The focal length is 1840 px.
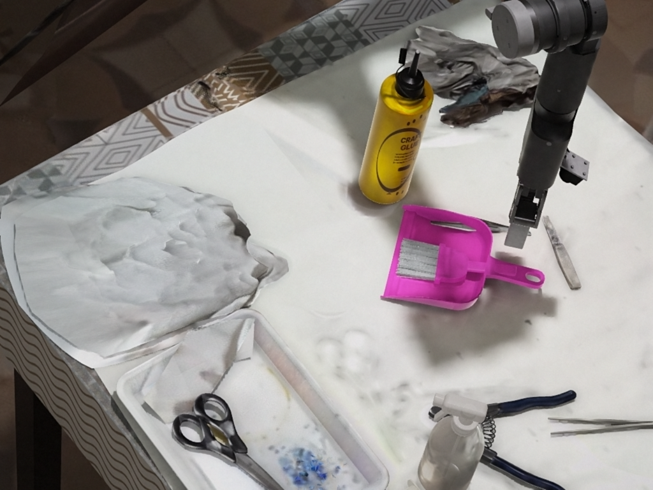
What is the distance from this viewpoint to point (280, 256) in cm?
213.2

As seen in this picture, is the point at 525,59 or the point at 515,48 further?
the point at 525,59

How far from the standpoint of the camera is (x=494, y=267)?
2136 mm

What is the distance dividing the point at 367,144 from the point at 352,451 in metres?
0.373

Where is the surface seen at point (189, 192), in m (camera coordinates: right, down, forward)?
(-0.158, -0.061, 2.132)

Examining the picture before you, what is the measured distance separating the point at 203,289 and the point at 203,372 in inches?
3.94

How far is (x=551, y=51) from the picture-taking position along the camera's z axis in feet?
5.901

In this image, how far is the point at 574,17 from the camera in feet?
5.835

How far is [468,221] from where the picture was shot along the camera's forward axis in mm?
2178

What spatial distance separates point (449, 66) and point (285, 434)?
55.4cm

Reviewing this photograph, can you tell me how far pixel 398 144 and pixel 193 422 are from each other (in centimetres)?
39.6

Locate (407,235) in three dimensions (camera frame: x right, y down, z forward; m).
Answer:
(0.096, -0.011, 2.170)

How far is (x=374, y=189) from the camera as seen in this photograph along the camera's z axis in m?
2.176

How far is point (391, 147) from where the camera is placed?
6.900 ft

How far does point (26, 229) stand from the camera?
2.096 meters

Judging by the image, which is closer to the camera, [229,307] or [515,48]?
[515,48]

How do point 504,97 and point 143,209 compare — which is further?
point 504,97
